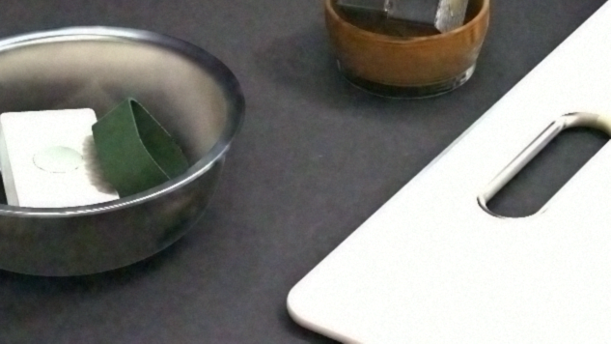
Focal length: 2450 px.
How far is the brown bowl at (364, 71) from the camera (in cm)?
96.4
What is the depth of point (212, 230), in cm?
89.8
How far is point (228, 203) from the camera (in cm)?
91.3
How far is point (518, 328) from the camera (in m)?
0.831
